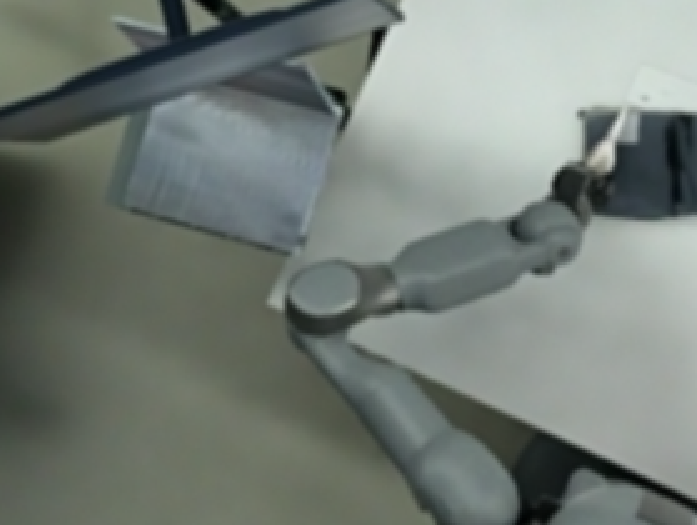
Operator: What is the distance between the camera and the folded cloth near (693,163) in m?
Robot: about 2.09 m
Operator: I need the depth offset of the surface at (306,226) relative to the surface at (408,421), please. I need it in m.
Robot: about 0.48 m
Operator: how far away is the surface at (433,163) from the camera in this shot
I need it in m.
Robot: about 2.21 m
Operator: Distance of the surface at (575,296) from the lens in m?
Robot: about 2.13 m
Operator: Measure the surface at (688,458) to the folded cloth near (693,163), straight line. I need it in m.
Robot: about 0.49 m
Operator: What's the spatial distance between the surface at (306,226) and the surface at (685,406) in m?
Robot: about 0.69 m
